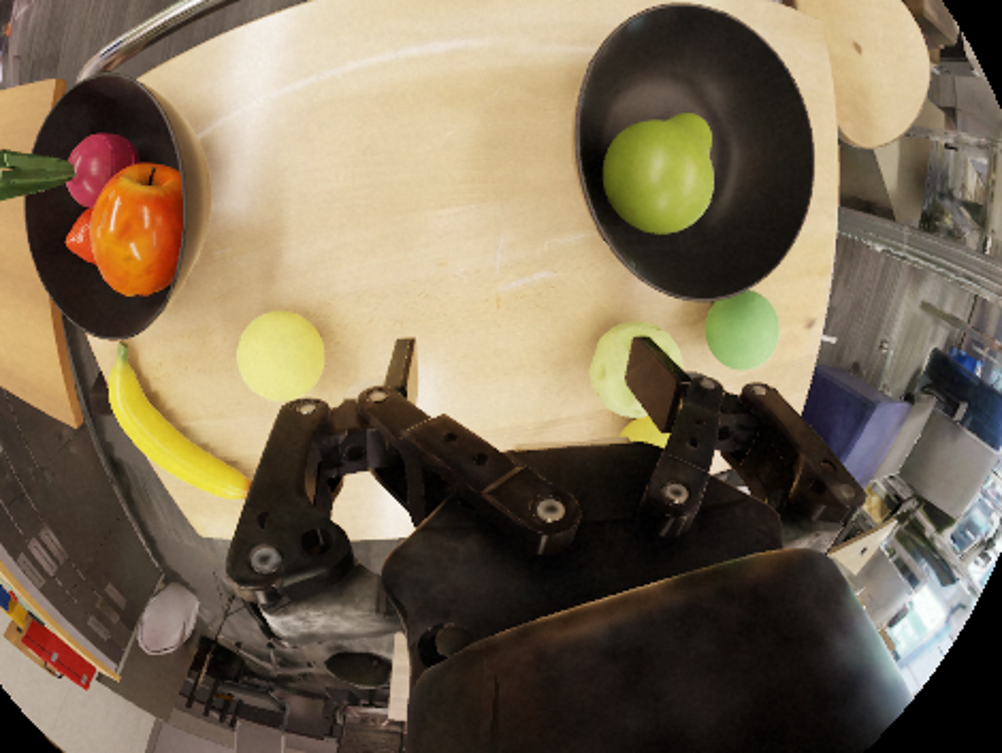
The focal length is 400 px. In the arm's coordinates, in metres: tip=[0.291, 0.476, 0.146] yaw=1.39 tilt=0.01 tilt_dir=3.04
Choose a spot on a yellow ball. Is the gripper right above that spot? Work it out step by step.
Yellow ball: pixel (273, 370)
Spot straight below the gripper: (492, 279)
Offset right in the picture ≈ -0.132 m
Offset up in the picture ≈ -0.036 m
Picture right, in the arm's axes = (cos(yaw), sin(yaw)) = (cos(1.39), sin(1.39)) = (0.180, 0.984)
Picture up, in the arm's axes = (-sin(yaw), cos(yaw)) = (-0.984, 0.180)
Move = offset right × picture right + offset up × picture up = -0.132 × (0.180, 0.984) + (-0.036) × (-0.984, 0.180) = (0.012, -0.136) m
New position = tip + move = (0.291, 0.476) + (0.012, -0.136) = (0.303, 0.340) m
Distance to move = √(0.012² + (-0.136)²) = 0.137 m
Lined up (within 0.02 m)? 0.137 ≥ 0.02, so no
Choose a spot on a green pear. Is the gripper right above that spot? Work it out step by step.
Green pear: pixel (661, 154)
Spot straight below the gripper: (492, 279)
Offset right in the picture ≈ 0.076 m
Offset up in the picture ≈ 0.086 m
Picture right, in the arm's axes = (cos(yaw), sin(yaw)) = (cos(1.39), sin(1.39)) = (0.180, 0.984)
Picture up, in the arm's axes = (-sin(yaw), cos(yaw)) = (-0.984, 0.180)
Move = offset right × picture right + offset up × picture up = 0.076 × (0.180, 0.984) + 0.086 × (-0.984, 0.180) = (-0.071, 0.090) m
New position = tip + move = (0.291, 0.476) + (-0.071, 0.090) = (0.220, 0.566) m
Distance to move = √((-0.071)² + 0.090²) = 0.115 m
Lined up (within 0.02 m)? 0.115 ≥ 0.02, so no
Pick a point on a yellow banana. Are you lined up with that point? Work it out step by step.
Yellow banana: pixel (216, 472)
Spot straight below the gripper: (492, 279)
Offset right in the picture ≈ -0.234 m
Offset up in the picture ≈ -0.160 m
Picture right, in the arm's axes = (cos(yaw), sin(yaw)) = (cos(1.39), sin(1.39)) = (0.180, 0.984)
Picture up, in the arm's axes = (-sin(yaw), cos(yaw)) = (-0.984, 0.180)
Move = offset right × picture right + offset up × picture up = -0.234 × (0.180, 0.984) + (-0.160) × (-0.984, 0.180) = (0.115, -0.259) m
New position = tip + move = (0.291, 0.476) + (0.115, -0.259) = (0.406, 0.217) m
Distance to move = √(0.115² + (-0.259)²) = 0.283 m
Lined up (within 0.02 m)? 0.283 ≥ 0.02, so no
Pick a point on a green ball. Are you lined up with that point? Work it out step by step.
Green ball: pixel (732, 329)
Spot straight below the gripper: (492, 279)
Offset right in the picture ≈ 0.163 m
Offset up in the picture ≈ -0.018 m
Picture right, in the arm's axes = (cos(yaw), sin(yaw)) = (cos(1.39), sin(1.39)) = (0.180, 0.984)
Picture up, in the arm's axes = (-sin(yaw), cos(yaw)) = (-0.984, 0.180)
Move = offset right × picture right + offset up × picture up = 0.163 × (0.180, 0.984) + (-0.018) × (-0.984, 0.180) = (0.047, 0.157) m
New position = tip + move = (0.291, 0.476) + (0.047, 0.157) = (0.338, 0.633) m
Distance to move = √(0.047² + 0.157²) = 0.164 m
Lined up (within 0.02 m)? 0.164 ≥ 0.02, so no
